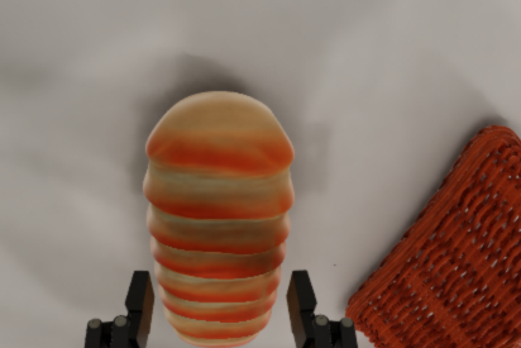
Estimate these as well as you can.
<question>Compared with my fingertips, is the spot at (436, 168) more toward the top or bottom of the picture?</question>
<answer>top</answer>
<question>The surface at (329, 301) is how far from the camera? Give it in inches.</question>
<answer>8.0in</answer>
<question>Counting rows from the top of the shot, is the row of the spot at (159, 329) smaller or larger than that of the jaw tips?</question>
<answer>larger</answer>
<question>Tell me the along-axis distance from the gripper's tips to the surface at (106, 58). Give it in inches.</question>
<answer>1.9in</answer>
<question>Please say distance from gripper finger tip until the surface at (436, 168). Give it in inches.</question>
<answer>5.6in</answer>
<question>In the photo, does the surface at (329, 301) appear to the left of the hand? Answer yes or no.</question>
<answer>no</answer>
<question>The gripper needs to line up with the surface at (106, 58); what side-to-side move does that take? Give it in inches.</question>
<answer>left 1.9in</answer>
